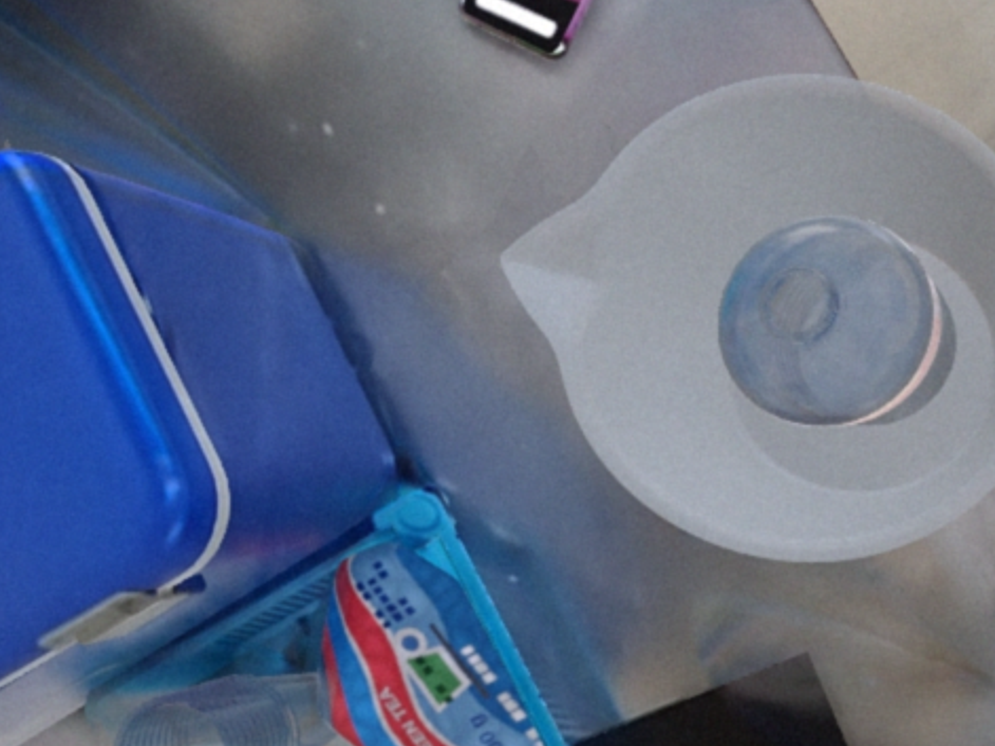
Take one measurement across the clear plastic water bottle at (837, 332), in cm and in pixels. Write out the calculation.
Real size ≈ 8.7 cm
Endpoints: (837, 215), (837, 426)
Size in the image = 426 - 215 = 211 px
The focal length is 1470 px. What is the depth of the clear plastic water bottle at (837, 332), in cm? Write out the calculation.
Depth = focal length · real size / size in the image = 1470 · 8.7 / 211 = 60.6 cm
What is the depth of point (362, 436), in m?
0.86
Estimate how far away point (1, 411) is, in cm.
65.1
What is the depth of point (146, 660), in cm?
88.8
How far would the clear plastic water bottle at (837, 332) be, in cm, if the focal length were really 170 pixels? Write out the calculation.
Depth = focal length · real size / size in the image = 170 · 8.7 / 211 = 7.0 cm
